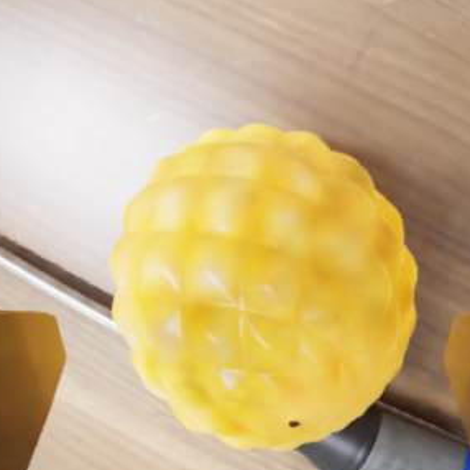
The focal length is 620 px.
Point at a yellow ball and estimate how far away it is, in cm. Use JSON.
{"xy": [268, 253], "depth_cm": 13.9}
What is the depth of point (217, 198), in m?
0.145
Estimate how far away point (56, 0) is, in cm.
21.9
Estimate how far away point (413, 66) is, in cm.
21.9
